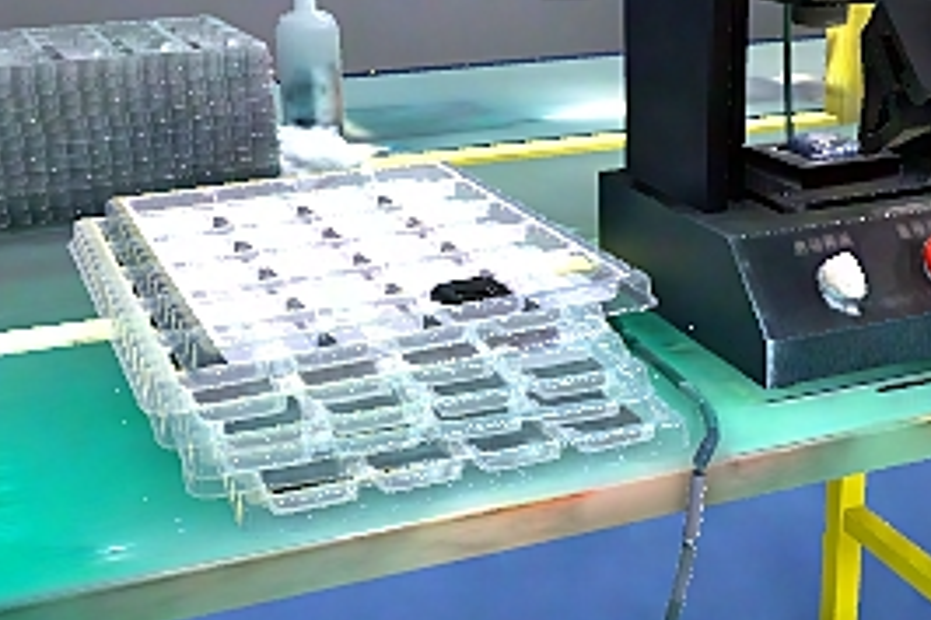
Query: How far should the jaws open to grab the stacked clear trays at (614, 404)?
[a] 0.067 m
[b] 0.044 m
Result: a
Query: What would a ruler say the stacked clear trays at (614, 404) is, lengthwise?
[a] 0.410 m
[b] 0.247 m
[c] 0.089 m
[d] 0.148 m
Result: b
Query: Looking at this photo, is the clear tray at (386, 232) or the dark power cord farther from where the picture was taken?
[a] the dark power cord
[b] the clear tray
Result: b
